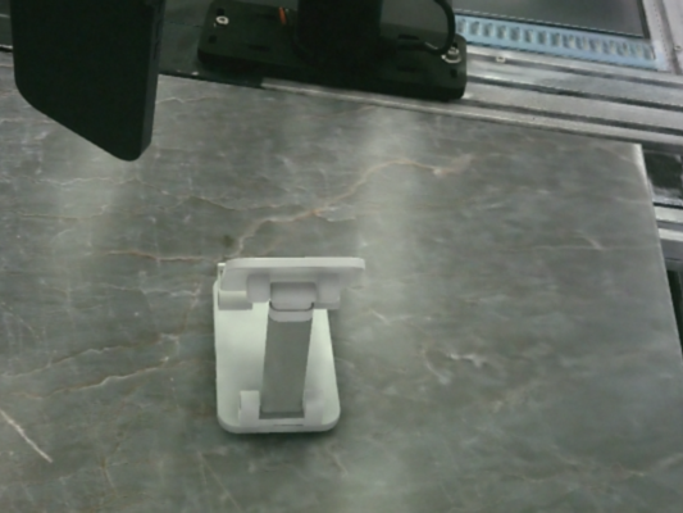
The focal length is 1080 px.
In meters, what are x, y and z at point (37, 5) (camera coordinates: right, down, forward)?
(-0.137, -0.113, 0.487)

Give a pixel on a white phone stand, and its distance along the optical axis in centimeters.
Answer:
(288, 372), 54.4 centimeters

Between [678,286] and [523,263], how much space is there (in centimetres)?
15.7

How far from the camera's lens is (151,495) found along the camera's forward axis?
0.543 meters

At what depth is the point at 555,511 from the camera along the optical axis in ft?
1.851

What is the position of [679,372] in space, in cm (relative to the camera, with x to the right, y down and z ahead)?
(20.0, 6.8, 64.1)

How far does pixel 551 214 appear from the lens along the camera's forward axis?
726mm

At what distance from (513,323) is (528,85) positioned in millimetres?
249

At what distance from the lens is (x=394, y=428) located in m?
0.589

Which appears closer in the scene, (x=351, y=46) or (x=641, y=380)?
(x=641, y=380)

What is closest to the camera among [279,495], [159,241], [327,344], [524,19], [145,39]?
[145,39]

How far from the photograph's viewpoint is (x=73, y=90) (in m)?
0.523

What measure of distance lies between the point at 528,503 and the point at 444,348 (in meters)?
0.108

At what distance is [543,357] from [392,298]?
3.78 inches

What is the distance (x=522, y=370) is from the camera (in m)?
0.628

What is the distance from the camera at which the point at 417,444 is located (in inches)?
22.97

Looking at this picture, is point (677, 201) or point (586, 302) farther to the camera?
point (677, 201)

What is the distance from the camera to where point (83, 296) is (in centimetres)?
62.9
